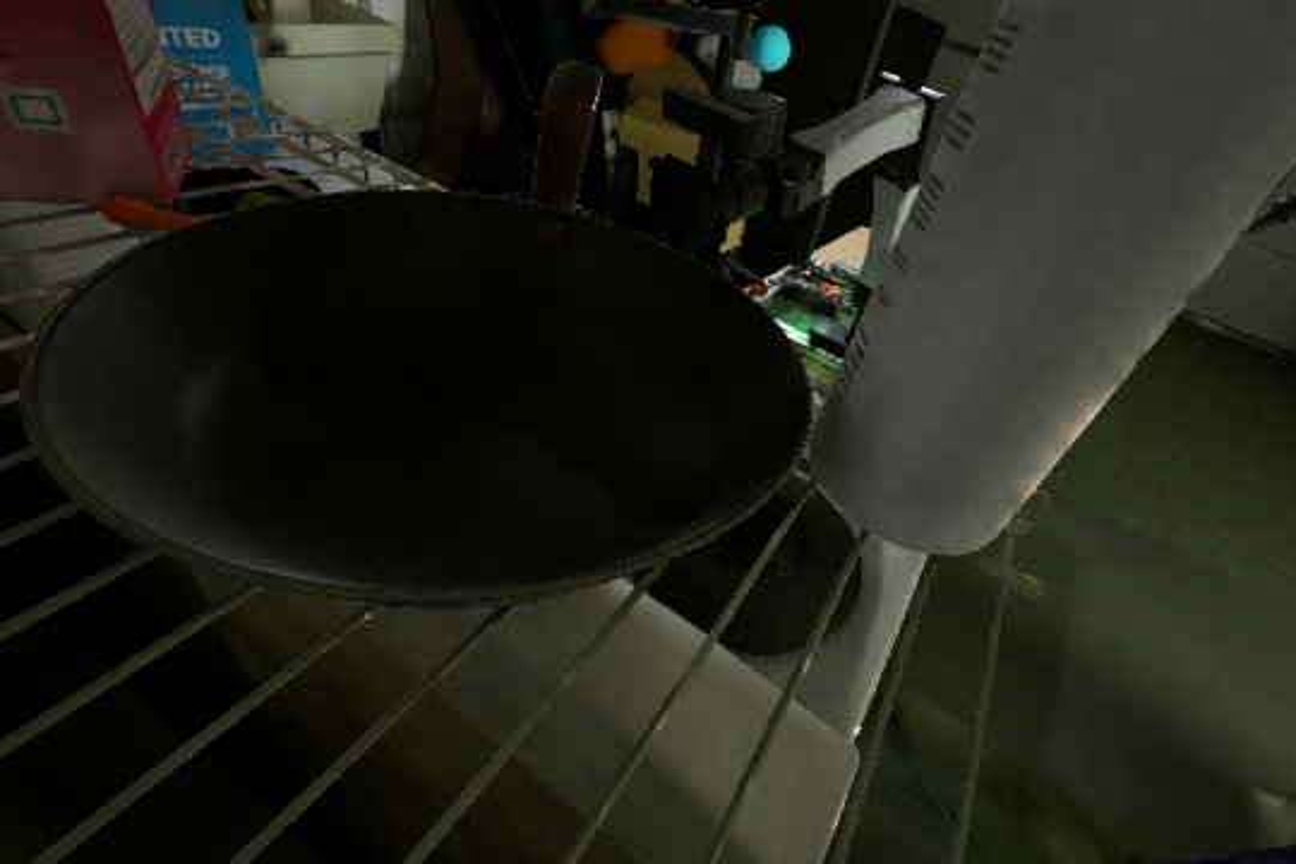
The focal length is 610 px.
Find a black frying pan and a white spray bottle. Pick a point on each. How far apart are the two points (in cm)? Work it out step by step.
Black frying pan: pixel (296, 409), depth ~ 19.0 cm
White spray bottle: pixel (1009, 342), depth ~ 15.8 cm
Difference in the image plane ~ 21.0 cm
Depth difference = 19.0 - 15.8 = 3.2 cm
Distance = sqrt(difference in the image plane**2 + depth difference**2) = sqrt(21.0**2 + 3.2**2) = 21.2 cm
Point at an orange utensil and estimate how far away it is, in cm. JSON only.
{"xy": [114, 212], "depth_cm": 23.4}
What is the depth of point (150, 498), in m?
0.130
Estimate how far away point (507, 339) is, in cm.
24.5
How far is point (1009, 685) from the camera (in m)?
1.628
